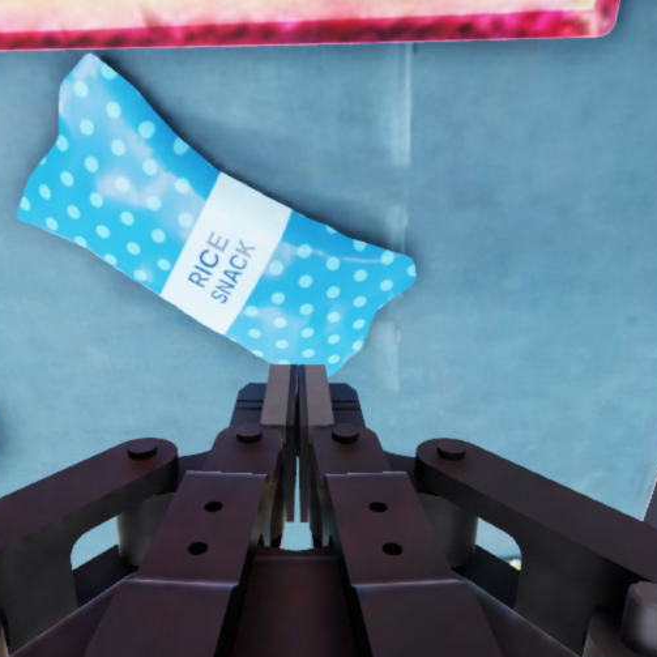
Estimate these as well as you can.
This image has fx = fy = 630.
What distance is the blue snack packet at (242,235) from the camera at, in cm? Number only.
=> 20.6
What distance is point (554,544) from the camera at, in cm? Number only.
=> 8.9
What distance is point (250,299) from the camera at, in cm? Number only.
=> 21.4
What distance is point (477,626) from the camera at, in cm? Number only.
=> 6.1
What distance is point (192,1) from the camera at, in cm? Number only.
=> 17.9
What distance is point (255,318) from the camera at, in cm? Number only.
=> 21.9
